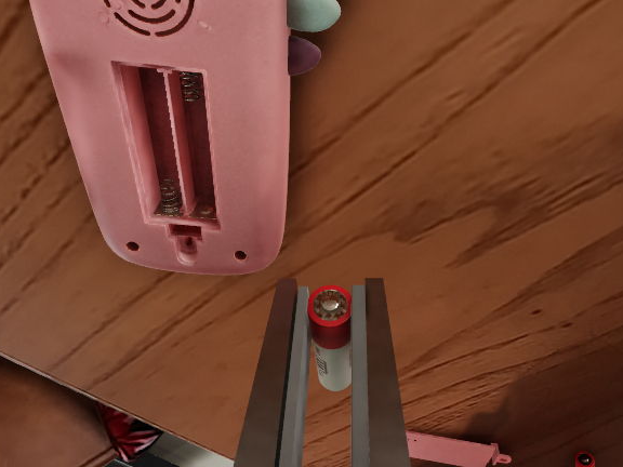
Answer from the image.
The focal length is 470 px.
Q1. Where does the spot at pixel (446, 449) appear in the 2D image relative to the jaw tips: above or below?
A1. below

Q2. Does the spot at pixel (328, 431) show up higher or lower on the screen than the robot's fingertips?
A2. lower

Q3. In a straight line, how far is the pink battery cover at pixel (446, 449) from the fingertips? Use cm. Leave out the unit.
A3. 20.8

